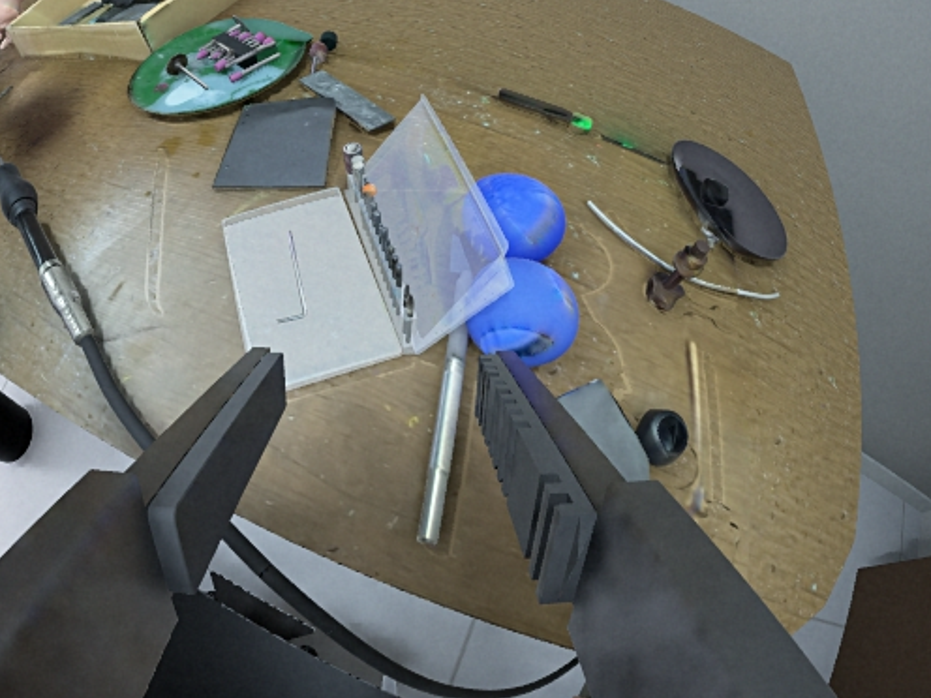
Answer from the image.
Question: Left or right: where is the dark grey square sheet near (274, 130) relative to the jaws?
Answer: Left

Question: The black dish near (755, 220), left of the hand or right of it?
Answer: Right

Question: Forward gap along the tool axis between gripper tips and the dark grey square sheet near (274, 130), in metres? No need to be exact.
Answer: About 0.20 metres

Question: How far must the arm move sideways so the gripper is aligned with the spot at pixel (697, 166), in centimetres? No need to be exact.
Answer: Right by 20 centimetres

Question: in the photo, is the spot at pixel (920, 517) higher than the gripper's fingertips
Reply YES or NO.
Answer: NO

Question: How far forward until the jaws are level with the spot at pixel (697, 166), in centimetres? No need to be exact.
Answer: About 20 centimetres

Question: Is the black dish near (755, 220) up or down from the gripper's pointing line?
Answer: Up

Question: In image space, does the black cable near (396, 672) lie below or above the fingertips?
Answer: Below

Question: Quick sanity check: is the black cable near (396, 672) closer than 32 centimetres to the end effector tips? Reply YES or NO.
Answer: YES

